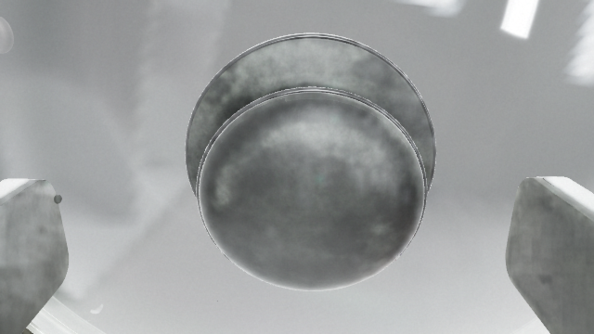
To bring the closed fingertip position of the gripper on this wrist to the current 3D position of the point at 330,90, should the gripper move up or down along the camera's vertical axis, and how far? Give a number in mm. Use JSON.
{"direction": "up", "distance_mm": 20}

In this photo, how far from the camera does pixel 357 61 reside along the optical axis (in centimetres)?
9.4

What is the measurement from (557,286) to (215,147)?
6.1cm

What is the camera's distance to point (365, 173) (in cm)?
8.0

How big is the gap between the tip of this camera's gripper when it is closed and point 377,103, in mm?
28

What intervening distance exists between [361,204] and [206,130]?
0.040 m

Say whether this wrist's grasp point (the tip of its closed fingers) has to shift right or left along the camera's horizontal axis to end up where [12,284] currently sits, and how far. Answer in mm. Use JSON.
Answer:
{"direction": "left", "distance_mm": 42}

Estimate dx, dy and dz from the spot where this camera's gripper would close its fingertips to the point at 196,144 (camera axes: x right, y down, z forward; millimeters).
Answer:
(-21, -11, 6)

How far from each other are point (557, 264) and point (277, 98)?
2.08 inches

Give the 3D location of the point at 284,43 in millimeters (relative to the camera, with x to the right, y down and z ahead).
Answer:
(-3, -26, 93)

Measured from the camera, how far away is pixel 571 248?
6.4 centimetres

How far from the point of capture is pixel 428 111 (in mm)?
99

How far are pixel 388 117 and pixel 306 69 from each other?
0.89 inches

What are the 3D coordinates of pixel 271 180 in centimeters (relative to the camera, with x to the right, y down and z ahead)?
(-0.5, 0.2, 8.0)

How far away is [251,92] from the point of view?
95mm

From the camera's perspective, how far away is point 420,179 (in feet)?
0.279

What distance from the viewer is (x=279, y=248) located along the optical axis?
3.37 inches

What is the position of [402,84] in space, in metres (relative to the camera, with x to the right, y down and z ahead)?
(0.023, -0.018, 0.096)

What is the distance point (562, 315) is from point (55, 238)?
0.086 meters

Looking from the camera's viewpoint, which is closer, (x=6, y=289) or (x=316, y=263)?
(x=6, y=289)

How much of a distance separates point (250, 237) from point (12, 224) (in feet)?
0.130

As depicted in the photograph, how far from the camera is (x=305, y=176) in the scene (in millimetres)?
79

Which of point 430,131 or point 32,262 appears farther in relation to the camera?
point 430,131

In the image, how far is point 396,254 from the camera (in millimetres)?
91
